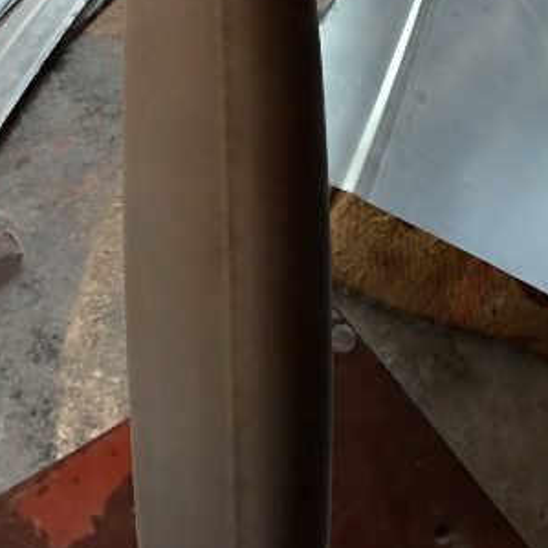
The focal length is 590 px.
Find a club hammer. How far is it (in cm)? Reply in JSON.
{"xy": [263, 186], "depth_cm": 8.7}
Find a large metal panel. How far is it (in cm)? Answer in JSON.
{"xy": [503, 118], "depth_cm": 22.9}
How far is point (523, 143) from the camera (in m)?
0.221
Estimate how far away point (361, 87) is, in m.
0.224
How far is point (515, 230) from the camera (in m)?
0.189
